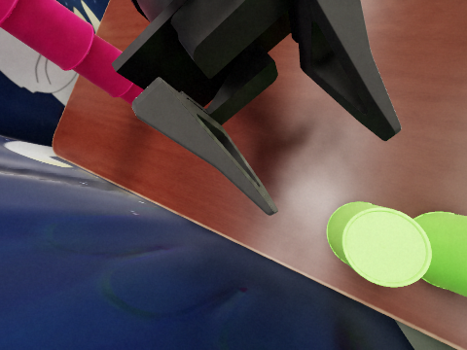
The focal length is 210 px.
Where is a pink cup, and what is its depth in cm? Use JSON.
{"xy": [56, 40], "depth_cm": 19.9}
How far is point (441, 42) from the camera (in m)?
0.196
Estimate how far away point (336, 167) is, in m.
0.209
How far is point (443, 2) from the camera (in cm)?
20.2
